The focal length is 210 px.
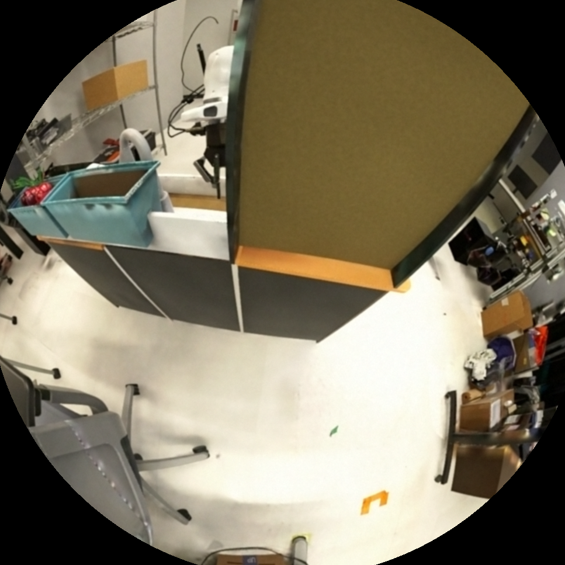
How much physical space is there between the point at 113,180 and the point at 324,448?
110.3cm

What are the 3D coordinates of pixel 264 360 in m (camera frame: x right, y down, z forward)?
(-0.078, 0.333, 0.835)

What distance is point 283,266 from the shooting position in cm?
38.3

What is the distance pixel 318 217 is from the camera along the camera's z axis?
0.31m

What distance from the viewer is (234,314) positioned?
0.65 m

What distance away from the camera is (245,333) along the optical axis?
87.9 cm

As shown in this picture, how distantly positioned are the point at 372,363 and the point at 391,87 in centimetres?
102.5

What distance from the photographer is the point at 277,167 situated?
0.24m

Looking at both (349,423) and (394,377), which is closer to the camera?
(349,423)

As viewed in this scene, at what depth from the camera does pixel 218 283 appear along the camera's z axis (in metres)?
0.46

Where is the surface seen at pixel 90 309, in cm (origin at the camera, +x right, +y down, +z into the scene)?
(-103.7, 15.1, 77.1)

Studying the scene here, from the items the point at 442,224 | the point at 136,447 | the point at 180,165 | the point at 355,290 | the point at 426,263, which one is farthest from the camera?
the point at 180,165

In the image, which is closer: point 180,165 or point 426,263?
point 426,263

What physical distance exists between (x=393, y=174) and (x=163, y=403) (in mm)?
1025

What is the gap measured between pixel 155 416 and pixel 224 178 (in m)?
0.94

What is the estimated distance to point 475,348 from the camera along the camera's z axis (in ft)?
3.28

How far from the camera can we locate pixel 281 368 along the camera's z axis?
829mm

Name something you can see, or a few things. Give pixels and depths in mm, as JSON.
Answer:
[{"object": "faucet", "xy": [146, 153], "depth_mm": 239}, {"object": "teal planter box", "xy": [84, 207], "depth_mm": 202}]
